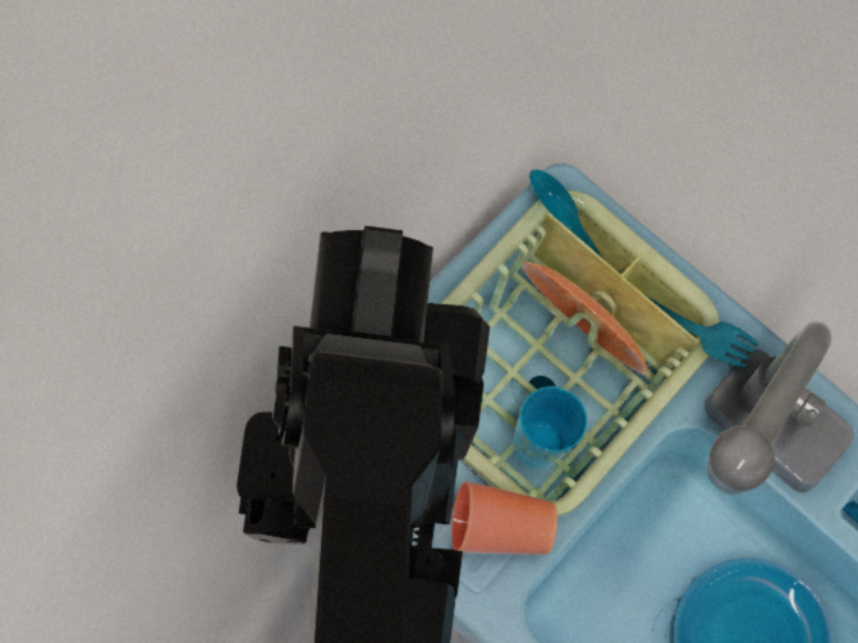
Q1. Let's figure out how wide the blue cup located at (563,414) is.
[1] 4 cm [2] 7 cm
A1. [1]

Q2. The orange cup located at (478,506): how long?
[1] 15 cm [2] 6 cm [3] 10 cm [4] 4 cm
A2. [2]

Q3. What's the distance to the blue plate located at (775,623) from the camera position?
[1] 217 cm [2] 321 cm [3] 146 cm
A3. [3]

